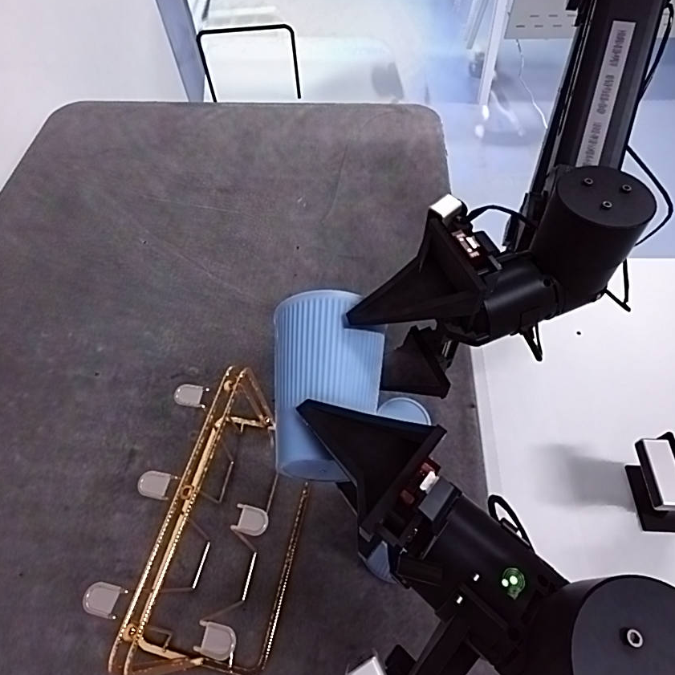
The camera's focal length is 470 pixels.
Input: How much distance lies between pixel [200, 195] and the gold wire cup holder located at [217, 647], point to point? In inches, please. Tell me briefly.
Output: 25.2 inches
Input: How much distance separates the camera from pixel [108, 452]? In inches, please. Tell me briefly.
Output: Pixel [108, 452] sits about 22.9 inches away.
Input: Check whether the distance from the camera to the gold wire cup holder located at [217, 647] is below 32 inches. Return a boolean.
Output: true
